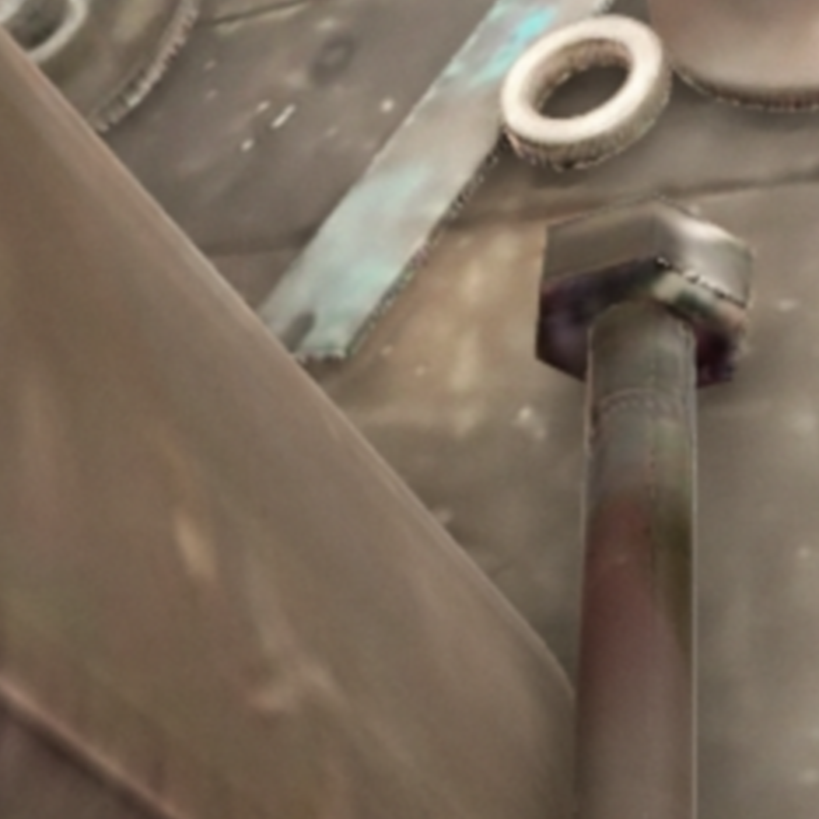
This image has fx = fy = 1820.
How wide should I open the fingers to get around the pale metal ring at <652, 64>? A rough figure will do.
3 cm.
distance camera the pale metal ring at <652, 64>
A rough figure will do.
29 cm.
